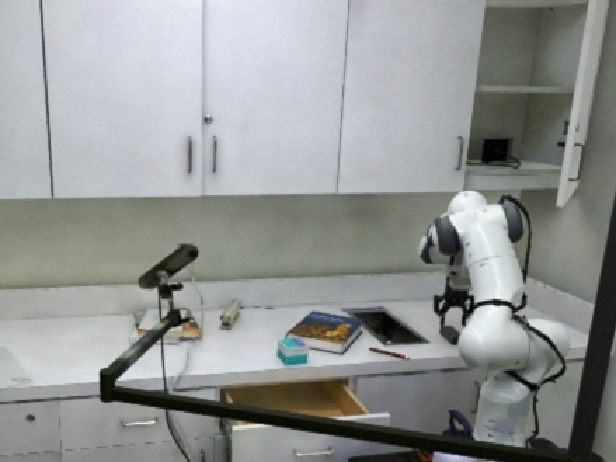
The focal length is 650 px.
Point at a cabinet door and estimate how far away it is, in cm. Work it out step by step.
Pixel: (272, 132)
Opposite edges: (202, 28), (346, 32)
Size in pixels = sqrt((346 - 202)^2 + (32 - 28)^2) = 144 px
Actual size: about 44.1 cm
Depth = focal length * actual size / size in pixels = 650 * 44.1 / 144 = 199.1 cm
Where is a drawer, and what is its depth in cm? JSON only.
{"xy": [3, 437], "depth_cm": 183.4}
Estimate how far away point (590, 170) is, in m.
2.25
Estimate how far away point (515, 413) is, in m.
1.46
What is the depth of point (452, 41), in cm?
204.5
